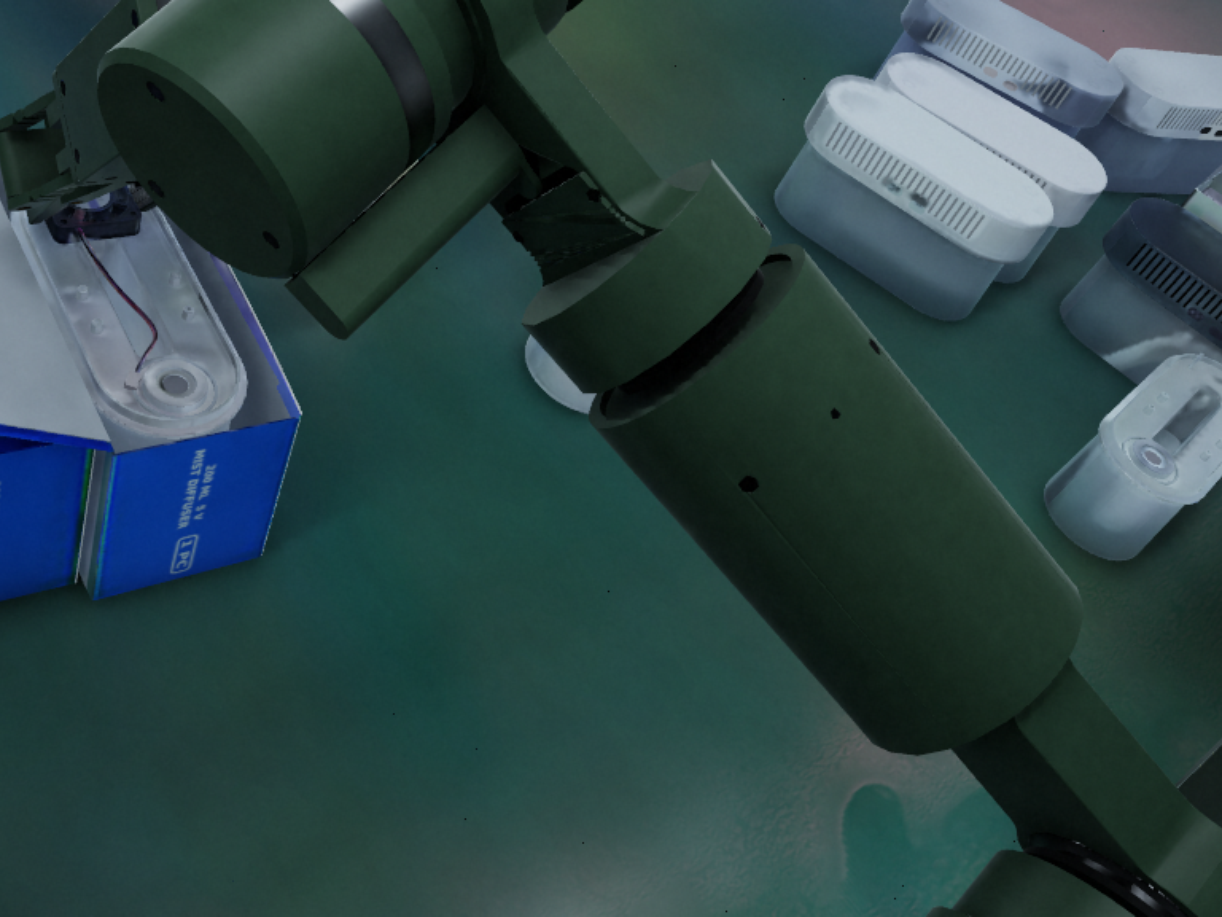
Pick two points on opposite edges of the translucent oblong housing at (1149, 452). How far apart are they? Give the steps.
Physical span ≈ 6.9 cm
Endpoints: (1109, 412), (1197, 501)
Span in pixels = sqrt((1197 - 1109)^2 + (501 - 412)^2) = 125 px
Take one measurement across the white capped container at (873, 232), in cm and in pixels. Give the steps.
Physical span ≈ 15.1 cm
Endpoints: (784, 175), (978, 299)
Span in pixels = sqrt((978 - 784)^2 + (299 - 175)^2) = 230 px
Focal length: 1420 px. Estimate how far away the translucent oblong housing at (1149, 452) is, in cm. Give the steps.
Distance = focal length * physical span / span in pixels = 1420 * 6.9 / 125 = 78.4 cm
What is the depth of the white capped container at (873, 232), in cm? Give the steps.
Distance = focal length * physical span / span in pixels = 1420 * 15.1 / 230 = 93.2 cm
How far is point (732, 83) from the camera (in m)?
1.054
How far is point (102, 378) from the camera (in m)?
0.572
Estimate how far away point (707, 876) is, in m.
0.616
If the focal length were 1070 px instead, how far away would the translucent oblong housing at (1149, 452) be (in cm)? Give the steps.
Distance = focal length * physical span / span in pixels = 1070 * 6.9 / 125 = 59.1 cm
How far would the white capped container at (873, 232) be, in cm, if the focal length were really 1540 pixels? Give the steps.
Distance = focal length * physical span / span in pixels = 1540 * 15.1 / 230 = 101.1 cm
